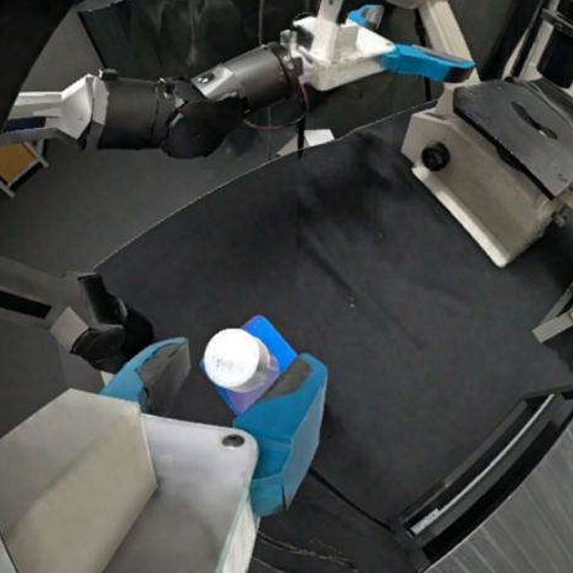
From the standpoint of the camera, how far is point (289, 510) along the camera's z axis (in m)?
0.305

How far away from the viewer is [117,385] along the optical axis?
0.125m

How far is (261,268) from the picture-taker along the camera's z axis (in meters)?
0.436

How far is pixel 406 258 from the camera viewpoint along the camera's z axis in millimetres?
416

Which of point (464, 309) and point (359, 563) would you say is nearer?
point (359, 563)

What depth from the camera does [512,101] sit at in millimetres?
297

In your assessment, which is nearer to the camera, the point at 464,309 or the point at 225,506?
the point at 225,506

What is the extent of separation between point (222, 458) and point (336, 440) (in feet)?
0.954

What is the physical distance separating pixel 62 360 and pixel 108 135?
451 mm

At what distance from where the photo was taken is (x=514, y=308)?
36.6 centimetres

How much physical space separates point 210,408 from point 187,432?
29.6 cm

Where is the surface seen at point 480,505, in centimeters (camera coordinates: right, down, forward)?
(23.6, 26.9, 27.0)

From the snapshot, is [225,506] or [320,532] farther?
[320,532]

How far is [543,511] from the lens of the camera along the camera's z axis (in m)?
0.144

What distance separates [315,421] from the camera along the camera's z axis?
12.9 cm

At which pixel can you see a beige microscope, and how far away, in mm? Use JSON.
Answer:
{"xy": [471, 139], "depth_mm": 348}

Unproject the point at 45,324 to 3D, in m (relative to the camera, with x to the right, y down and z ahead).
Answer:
(-0.252, 0.030, 0.262)

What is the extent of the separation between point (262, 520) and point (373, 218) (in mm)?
436
